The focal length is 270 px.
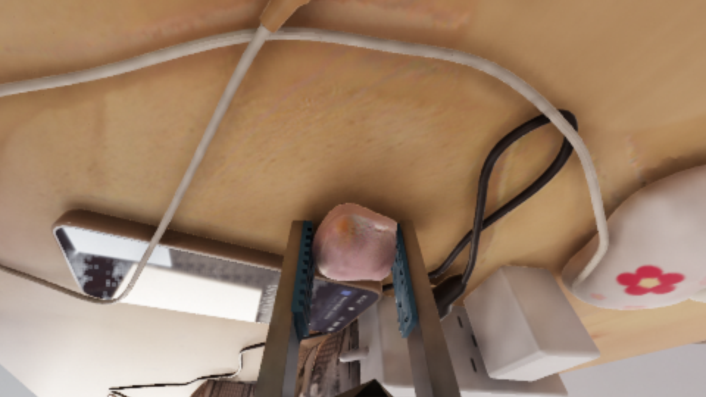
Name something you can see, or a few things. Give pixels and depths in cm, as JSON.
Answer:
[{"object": "white charger plug", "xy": [516, 346], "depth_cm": 13.9}, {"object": "white charging cable", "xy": [272, 19], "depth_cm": 6.3}, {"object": "black cord", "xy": [455, 288], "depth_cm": 15.3}]

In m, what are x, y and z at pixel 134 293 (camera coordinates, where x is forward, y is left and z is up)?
(0.151, 0.128, -0.055)

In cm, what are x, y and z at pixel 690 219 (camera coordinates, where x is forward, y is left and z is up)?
(9.9, -11.9, -0.7)

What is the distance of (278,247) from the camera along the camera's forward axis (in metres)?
0.141

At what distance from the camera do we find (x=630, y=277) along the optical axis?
12.2 cm

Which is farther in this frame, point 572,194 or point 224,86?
point 572,194

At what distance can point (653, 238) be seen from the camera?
0.108 m

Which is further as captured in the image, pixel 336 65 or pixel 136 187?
pixel 136 187

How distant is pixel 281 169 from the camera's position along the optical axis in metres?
0.104

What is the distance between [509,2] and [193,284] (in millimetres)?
179

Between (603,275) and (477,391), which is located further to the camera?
(477,391)

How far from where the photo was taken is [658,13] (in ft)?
0.238

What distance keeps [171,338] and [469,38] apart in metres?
0.305

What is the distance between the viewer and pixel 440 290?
0.522 feet

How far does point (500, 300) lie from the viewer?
6.05 inches

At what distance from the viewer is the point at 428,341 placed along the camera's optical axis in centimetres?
8.5

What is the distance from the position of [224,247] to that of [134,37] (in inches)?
3.62
